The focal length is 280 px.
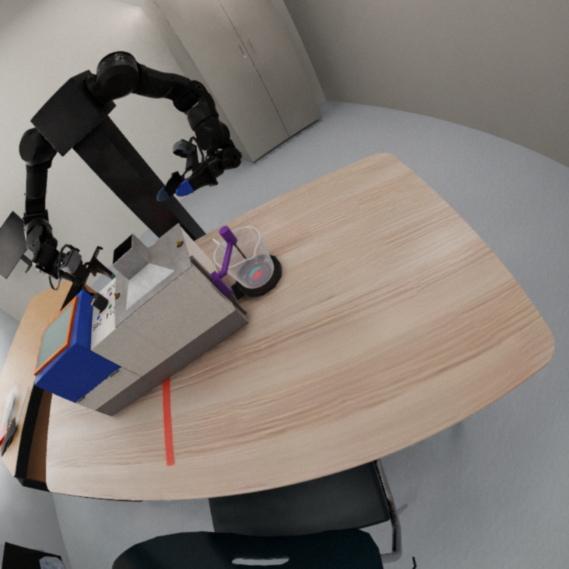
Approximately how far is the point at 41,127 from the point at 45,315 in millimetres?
967

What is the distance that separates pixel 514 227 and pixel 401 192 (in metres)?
1.13

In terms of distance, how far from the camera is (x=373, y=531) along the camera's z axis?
69.0 cm

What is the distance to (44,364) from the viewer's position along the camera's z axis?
35.0 cm

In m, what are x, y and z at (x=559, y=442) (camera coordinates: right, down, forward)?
(1.017, 0.584, 0.551)

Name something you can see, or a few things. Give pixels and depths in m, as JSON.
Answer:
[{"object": "spectrometer", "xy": [164, 329], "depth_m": 0.413}, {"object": "orange-framed panel", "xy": [55, 330], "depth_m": 0.392}]

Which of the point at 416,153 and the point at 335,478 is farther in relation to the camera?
the point at 416,153

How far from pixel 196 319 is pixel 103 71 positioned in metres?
0.56

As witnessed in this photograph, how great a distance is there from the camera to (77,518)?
1048 mm

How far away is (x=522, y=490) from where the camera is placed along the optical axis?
0.54m

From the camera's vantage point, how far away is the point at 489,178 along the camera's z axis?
52.48 inches

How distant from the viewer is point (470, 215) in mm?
1258

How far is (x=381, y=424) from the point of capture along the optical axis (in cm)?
31.8

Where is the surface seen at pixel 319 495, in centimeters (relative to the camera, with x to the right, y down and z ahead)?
(7.8, 46.6, 49.5)

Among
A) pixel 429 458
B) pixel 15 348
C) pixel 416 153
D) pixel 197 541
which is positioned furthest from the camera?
pixel 416 153

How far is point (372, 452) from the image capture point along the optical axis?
0.987 ft

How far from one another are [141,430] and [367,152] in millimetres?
2155

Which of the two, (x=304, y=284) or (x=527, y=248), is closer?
(x=304, y=284)
